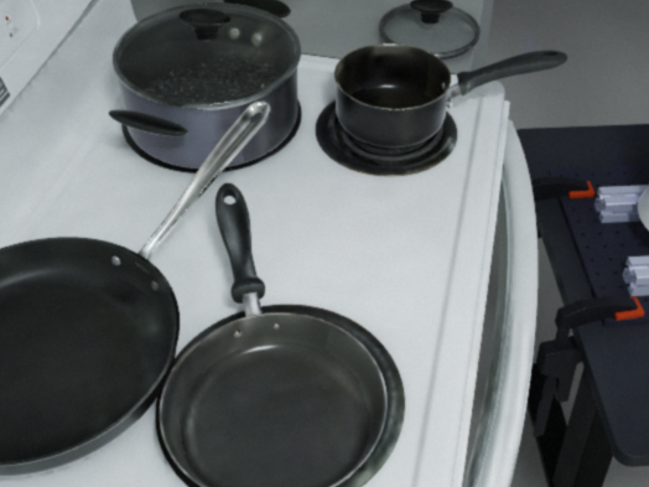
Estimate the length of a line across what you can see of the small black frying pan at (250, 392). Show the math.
True span: about 17.8 cm
Opposite edges: (161, 431), (306, 314)
Span in pixels = sqrt((306 - 161)^2 + (431 - 314)^2) = 186 px
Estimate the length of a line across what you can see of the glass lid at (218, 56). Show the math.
True span: about 22.9 cm
Opposite edges: (112, 56), (300, 56)
Span in pixels = 300 - 112 = 188 px
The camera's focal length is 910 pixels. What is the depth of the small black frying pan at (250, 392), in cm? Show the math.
Depth = focal length * true span / span in pixels = 910 * 17.8 / 186 = 87.1 cm
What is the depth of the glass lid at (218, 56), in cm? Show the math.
Depth = focal length * true span / span in pixels = 910 * 22.9 / 188 = 110.8 cm
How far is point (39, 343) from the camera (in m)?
0.899
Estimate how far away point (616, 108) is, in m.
2.827
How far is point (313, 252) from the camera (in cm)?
103.4
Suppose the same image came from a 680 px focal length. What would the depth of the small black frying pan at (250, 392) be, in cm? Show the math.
Depth = focal length * true span / span in pixels = 680 * 17.8 / 186 = 65.1 cm
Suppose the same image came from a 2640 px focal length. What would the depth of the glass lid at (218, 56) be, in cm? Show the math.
Depth = focal length * true span / span in pixels = 2640 * 22.9 / 188 = 321.6 cm
